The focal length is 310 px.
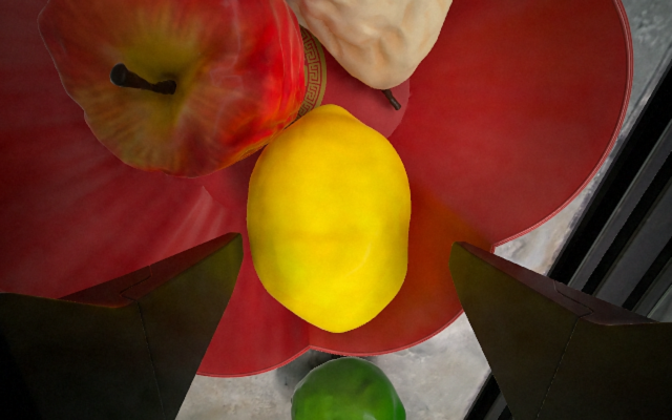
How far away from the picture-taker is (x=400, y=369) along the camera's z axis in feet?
0.682

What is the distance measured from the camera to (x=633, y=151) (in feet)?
0.528

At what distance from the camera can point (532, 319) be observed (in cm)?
7.1

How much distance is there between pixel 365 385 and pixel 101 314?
16.1 centimetres

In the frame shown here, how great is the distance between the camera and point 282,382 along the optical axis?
21.2cm

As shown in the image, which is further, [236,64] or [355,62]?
[355,62]

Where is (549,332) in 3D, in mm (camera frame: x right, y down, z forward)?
(46, 26, 66)

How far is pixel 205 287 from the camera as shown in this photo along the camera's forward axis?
0.082 m

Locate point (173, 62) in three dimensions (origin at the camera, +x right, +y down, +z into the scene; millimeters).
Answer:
(-41, -38, 79)

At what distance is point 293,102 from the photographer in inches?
4.02

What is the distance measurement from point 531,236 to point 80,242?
227 mm

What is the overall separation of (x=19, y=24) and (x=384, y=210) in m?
0.160

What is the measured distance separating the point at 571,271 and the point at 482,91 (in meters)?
0.126

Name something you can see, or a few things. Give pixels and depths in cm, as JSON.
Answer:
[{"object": "large yellow lemon", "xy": [353, 209], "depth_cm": 9.8}]

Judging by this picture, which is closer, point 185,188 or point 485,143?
point 485,143

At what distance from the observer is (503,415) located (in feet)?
0.759

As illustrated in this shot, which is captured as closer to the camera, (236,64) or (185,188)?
(236,64)

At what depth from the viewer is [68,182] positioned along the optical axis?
140mm
